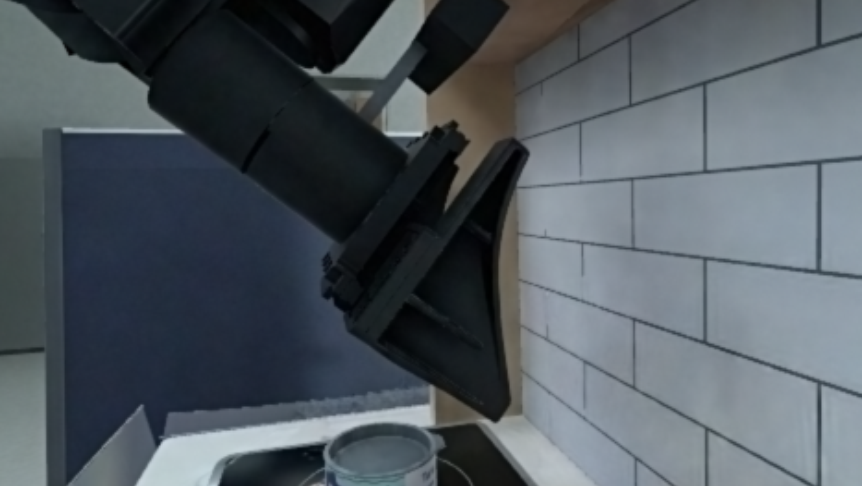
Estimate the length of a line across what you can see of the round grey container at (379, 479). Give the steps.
Real size: about 6.1 cm
Opposite edges: (324, 474), (435, 474)
Size in pixels = 435 - 324 = 111 px
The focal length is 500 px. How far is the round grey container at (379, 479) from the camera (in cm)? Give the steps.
Distance from the camera = focal length * real size / size in pixels = 500 * 6.1 / 111 = 27.5 cm
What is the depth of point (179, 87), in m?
0.20
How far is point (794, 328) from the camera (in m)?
0.18
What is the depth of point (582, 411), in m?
0.32
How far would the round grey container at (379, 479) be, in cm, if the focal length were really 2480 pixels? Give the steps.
Distance from the camera = focal length * real size / size in pixels = 2480 * 6.1 / 111 = 136.3 cm
